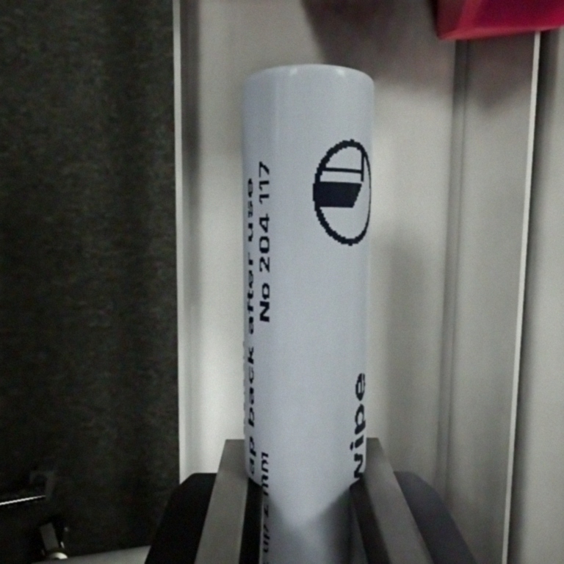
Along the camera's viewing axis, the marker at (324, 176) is 6 centimetres out.
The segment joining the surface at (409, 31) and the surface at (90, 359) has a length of 72 centimetres.
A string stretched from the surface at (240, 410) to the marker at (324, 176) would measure 7 centimetres.
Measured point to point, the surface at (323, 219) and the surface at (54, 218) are 73 centimetres apart.
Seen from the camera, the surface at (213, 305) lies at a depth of 11 centimetres.
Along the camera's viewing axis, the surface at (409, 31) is 11 centimetres out.
